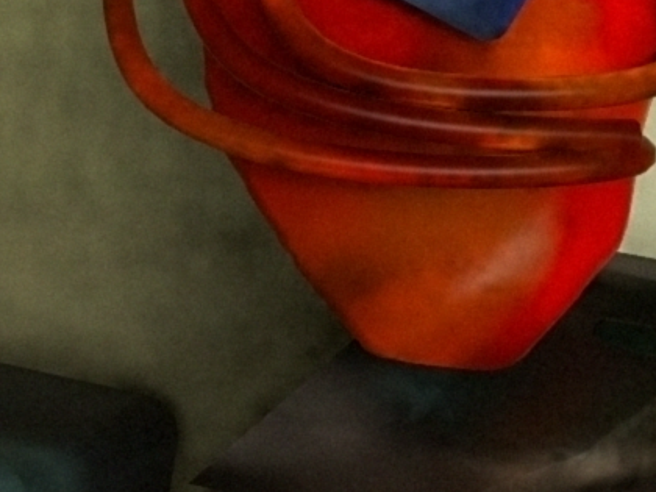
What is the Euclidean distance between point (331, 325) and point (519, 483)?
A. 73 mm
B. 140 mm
B. 140 mm
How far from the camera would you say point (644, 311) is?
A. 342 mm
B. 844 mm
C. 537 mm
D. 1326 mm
A. 342 mm
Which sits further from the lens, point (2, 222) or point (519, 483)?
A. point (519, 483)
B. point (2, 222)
B. point (2, 222)
